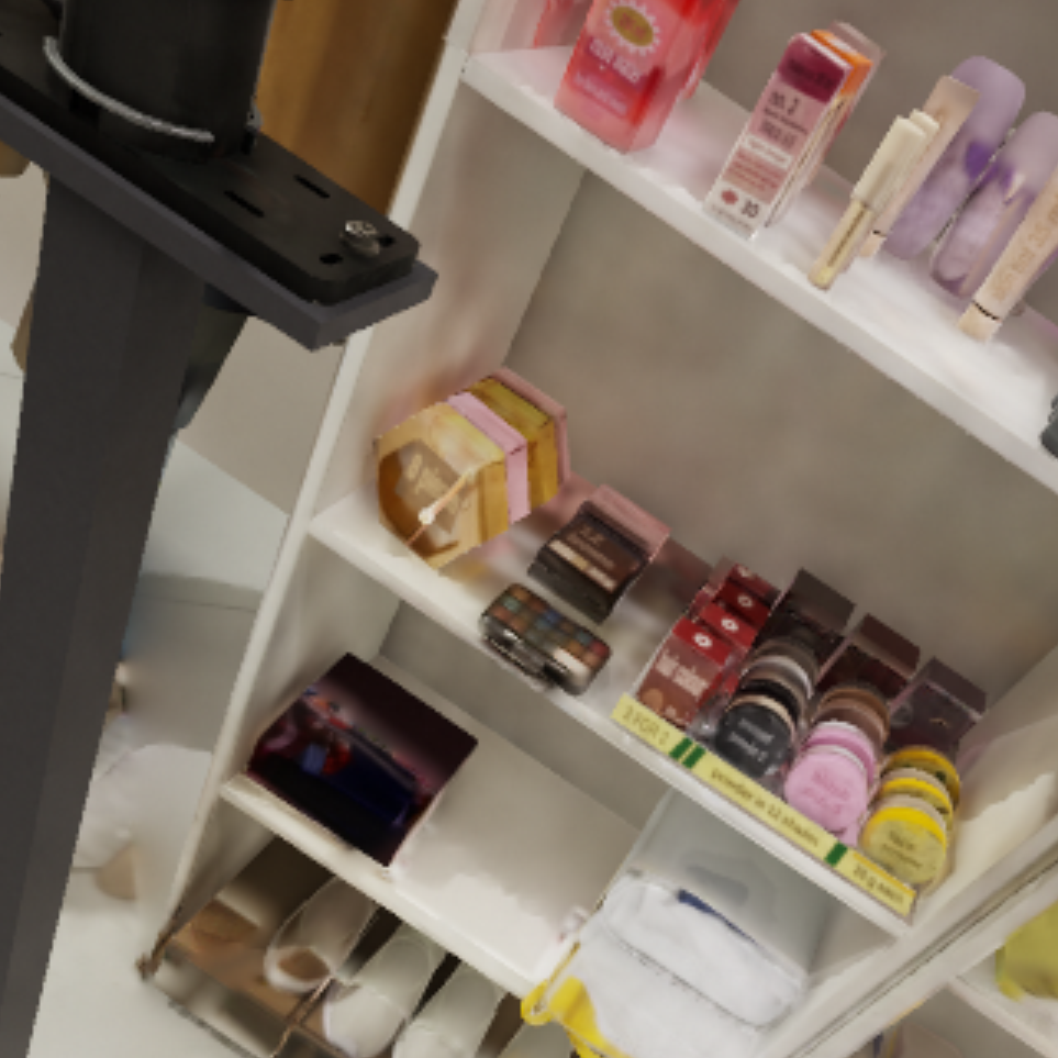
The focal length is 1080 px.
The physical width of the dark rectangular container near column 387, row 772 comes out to 7 inches.
